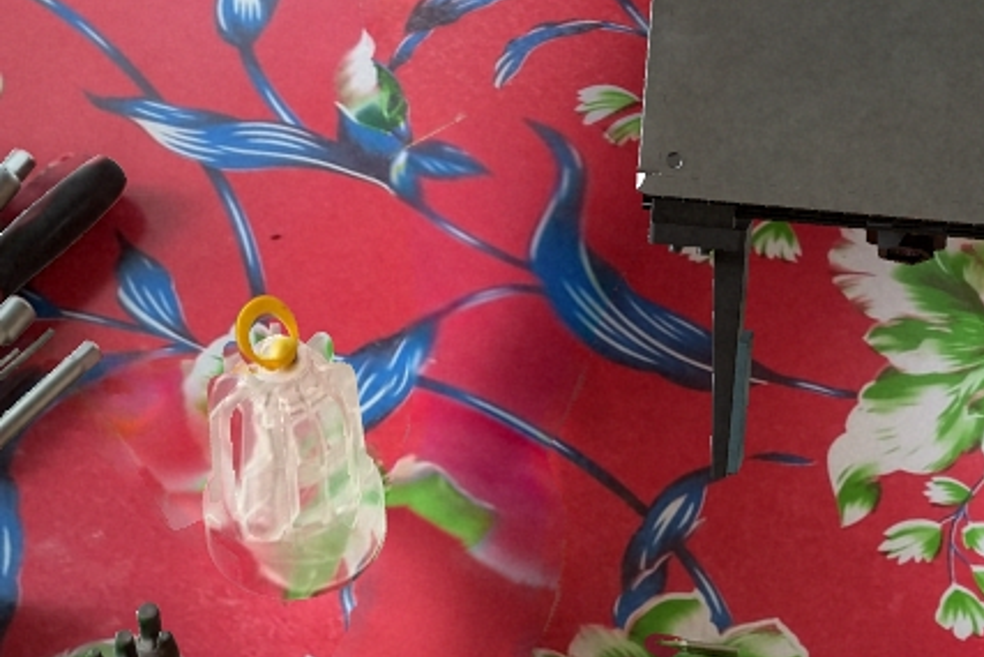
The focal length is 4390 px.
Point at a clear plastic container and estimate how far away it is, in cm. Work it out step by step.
Location: (266, 489)
Endpoints: (212, 447), (366, 447)
Size in the image = 366 − 212 = 154 px
True size ≈ 4.7 cm
Distance = focal length × true size / size in the image = 4390 × 4.7 / 154 = 134.0 cm
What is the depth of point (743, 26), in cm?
122.5
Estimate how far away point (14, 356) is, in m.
1.397
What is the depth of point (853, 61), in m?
1.226
